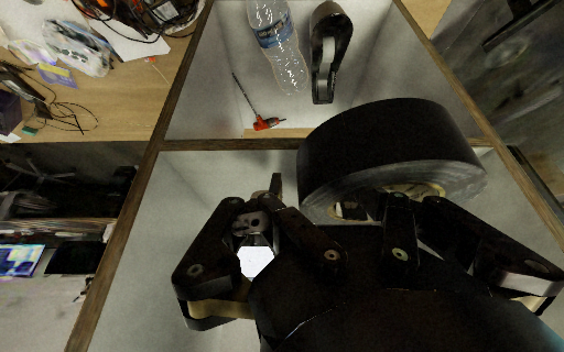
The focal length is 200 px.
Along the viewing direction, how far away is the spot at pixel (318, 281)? Close to 70 millimeters.
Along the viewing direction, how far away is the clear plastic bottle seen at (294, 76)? Close to 368 millimeters.
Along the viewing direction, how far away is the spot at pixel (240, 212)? Close to 113 millimeters.
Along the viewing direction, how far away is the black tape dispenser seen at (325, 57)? Close to 336 millimeters.
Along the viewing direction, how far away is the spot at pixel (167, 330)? Close to 180 millimeters.
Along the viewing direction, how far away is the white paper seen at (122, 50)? Close to 673 millimeters.
